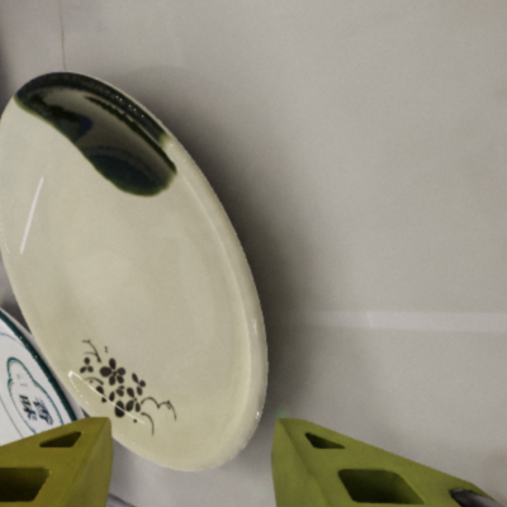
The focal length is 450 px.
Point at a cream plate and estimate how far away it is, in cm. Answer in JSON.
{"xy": [112, 293], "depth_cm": 19.1}
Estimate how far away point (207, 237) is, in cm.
13.9
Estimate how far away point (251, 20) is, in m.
0.112
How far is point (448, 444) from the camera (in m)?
0.118
